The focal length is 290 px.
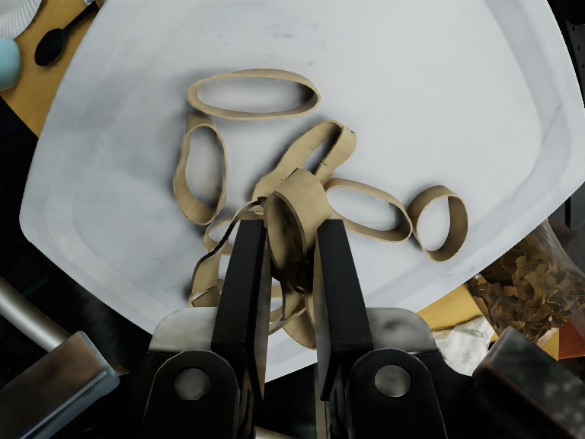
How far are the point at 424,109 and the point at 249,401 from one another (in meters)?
0.14

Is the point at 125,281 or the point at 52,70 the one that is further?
the point at 52,70

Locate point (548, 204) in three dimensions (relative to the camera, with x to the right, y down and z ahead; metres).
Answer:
(0.171, -0.010, 0.142)

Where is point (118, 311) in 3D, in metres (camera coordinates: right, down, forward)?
(-0.140, 0.074, 0.199)

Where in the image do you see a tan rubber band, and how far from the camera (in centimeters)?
(202, 276), 8.6 centimeters

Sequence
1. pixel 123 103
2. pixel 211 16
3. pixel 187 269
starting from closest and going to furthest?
pixel 211 16, pixel 123 103, pixel 187 269

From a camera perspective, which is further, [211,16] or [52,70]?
[52,70]

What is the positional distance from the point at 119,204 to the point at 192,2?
4.62 inches

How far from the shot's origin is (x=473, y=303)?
1.417ft

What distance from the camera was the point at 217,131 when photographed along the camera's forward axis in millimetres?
120

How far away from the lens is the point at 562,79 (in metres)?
0.10

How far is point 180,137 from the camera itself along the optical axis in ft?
0.43

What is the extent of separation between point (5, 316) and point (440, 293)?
0.44 metres

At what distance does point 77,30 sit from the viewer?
210mm

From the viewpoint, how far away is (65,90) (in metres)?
0.11

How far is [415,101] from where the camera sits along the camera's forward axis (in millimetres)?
121

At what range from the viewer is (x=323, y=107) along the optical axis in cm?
12.4

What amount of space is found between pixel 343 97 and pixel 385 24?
3.9cm

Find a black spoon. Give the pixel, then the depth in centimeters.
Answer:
(48, 46), 21.2 centimeters
